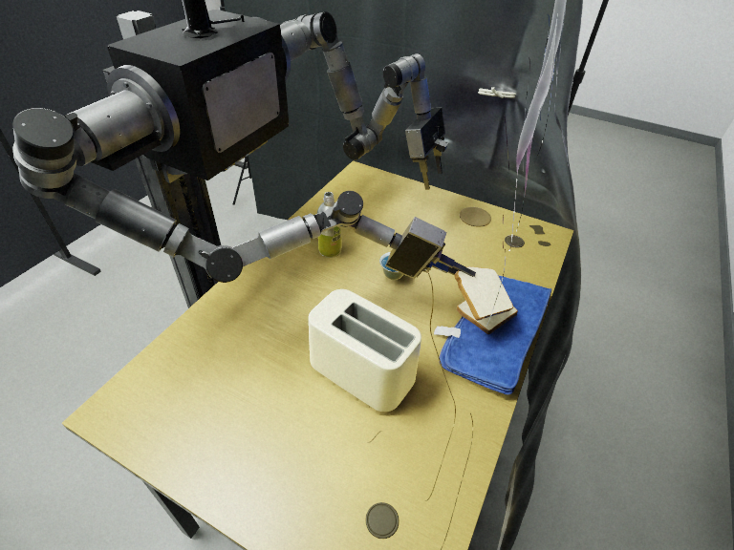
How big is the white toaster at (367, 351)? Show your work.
Physical size ≈ 25.8 cm
Edges: (308, 316), (414, 380)
Size in pixels = √((414 - 308)² + (380 - 316)²) = 124 px
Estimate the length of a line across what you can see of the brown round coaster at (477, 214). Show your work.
Physical size ≈ 10.1 cm
Edges: (459, 217), (491, 217)
Size in pixels = 491 - 459 = 32 px
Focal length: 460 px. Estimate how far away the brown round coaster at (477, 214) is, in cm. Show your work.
Distance = focal length × physical size / size in pixels = 460 × 10.1 / 32 = 145.2 cm
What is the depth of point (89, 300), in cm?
213.9
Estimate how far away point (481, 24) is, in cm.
152.7
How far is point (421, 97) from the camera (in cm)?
116.8
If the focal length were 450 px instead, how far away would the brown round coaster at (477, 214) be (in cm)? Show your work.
Distance = focal length × physical size / size in pixels = 450 × 10.1 / 32 = 142.0 cm
